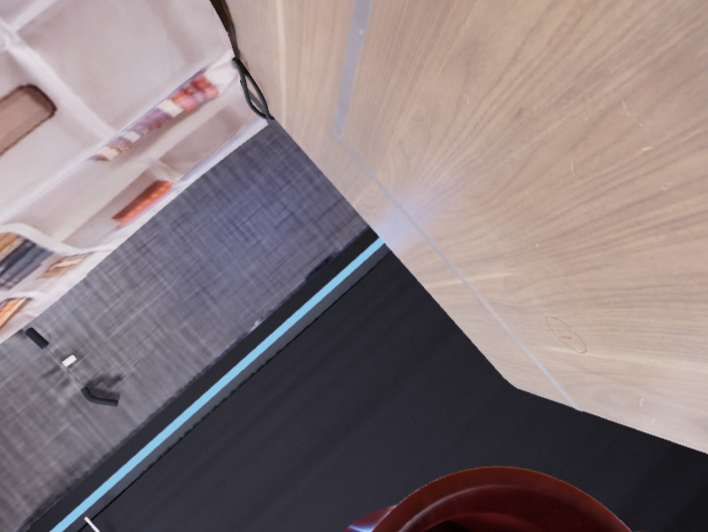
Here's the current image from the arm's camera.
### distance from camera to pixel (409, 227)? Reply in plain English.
About 734 millimeters from the camera.

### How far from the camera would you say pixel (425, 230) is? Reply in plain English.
The depth is 686 millimeters.

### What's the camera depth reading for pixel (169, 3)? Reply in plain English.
608 millimeters or so.

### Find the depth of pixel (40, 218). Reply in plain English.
846 millimeters from the camera.

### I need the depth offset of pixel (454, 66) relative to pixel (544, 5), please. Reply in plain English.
103 millimeters more distance.

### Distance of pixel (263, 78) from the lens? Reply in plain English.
Pixel (263, 78) sits about 788 millimeters away.

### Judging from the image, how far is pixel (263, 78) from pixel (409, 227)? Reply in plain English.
I'd say 297 millimeters.

